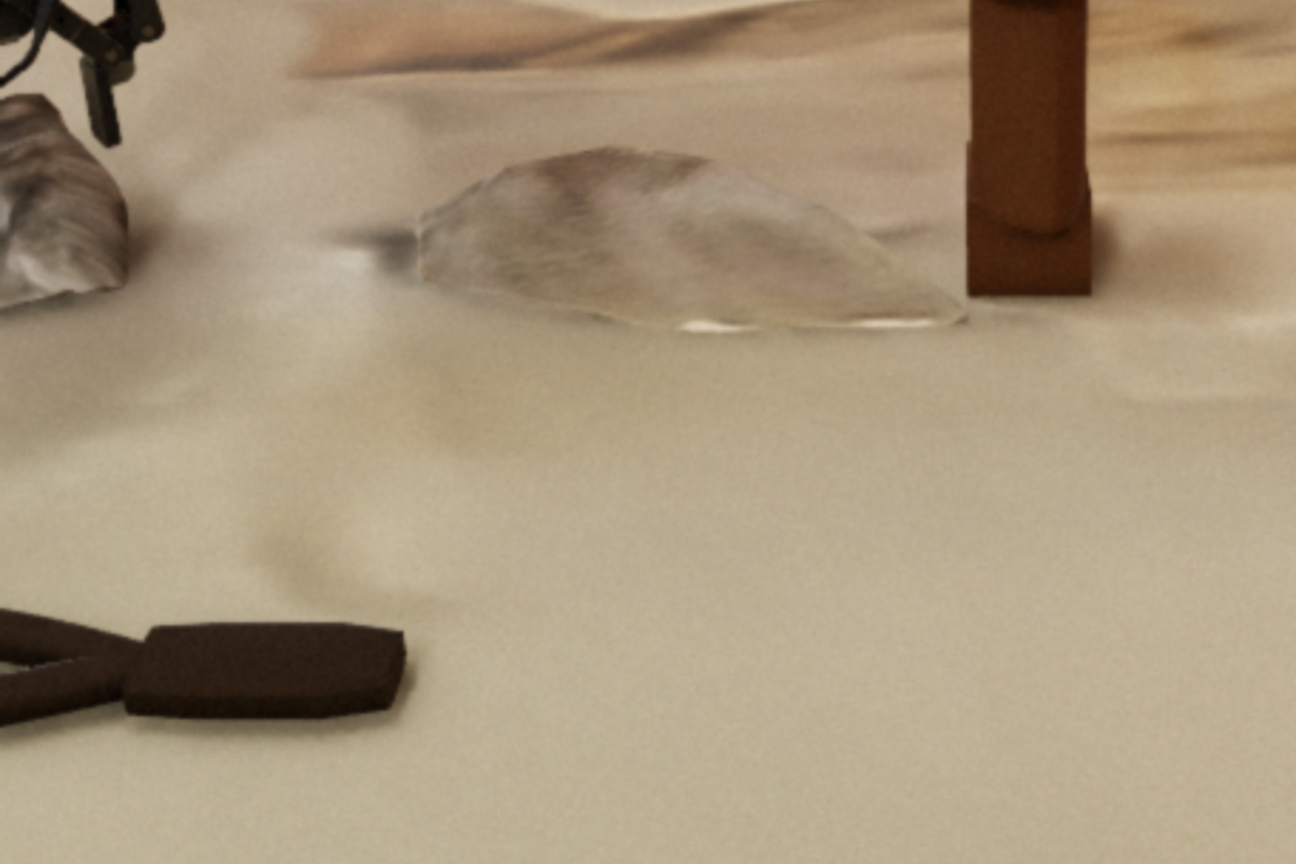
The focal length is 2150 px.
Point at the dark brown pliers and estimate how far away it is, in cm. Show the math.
Location: (117, 672)
Edge pixels: (22, 667), (402, 667)
Apparent size = 402 - 22 = 380 px
Physical size ≈ 11.9 cm
Depth = focal length * physical size / apparent size = 2150 * 11.9 / 380 = 67.3 cm
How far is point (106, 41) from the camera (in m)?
0.932
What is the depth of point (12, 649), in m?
0.682
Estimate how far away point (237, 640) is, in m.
0.673
